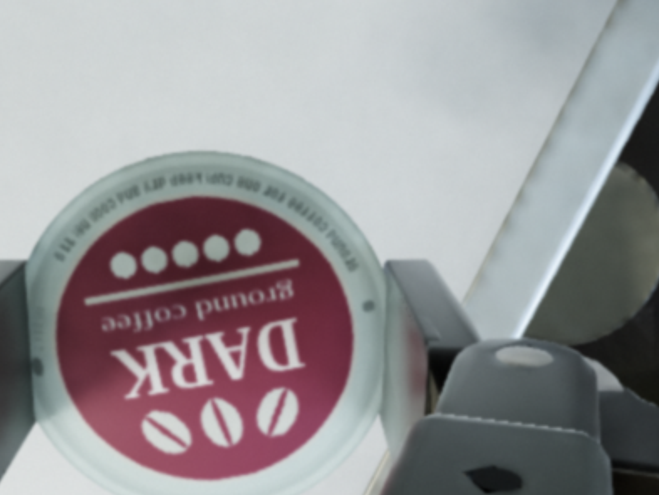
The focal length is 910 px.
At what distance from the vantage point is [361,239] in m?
0.116

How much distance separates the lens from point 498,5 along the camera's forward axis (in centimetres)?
21.5

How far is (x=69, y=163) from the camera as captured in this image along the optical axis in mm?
216

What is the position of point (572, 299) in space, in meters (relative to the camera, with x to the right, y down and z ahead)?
(0.119, 0.026, 0.452)

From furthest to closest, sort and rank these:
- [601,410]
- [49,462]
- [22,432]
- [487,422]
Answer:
[49,462], [22,432], [601,410], [487,422]

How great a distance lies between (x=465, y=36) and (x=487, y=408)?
164 millimetres

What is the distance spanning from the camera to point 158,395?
4.64 inches

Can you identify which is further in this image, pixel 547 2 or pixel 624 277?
pixel 624 277

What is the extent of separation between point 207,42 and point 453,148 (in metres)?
0.065

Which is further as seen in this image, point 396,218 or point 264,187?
point 396,218

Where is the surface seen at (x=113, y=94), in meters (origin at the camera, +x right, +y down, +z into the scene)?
(-0.051, -0.036, 0.213)

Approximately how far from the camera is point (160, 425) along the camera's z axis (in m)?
0.119

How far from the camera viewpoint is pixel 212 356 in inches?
4.61

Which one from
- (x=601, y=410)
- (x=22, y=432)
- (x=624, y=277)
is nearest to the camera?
(x=601, y=410)

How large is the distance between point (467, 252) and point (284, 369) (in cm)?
12.1

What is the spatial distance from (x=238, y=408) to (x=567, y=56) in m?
0.139

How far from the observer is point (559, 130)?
0.223 metres

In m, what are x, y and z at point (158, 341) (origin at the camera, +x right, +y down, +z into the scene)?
(-0.022, 0.012, 0.116)

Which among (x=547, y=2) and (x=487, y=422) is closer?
(x=487, y=422)

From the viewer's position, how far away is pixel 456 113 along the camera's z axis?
0.221 metres

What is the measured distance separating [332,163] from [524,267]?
5.6cm

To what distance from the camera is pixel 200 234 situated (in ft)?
0.373
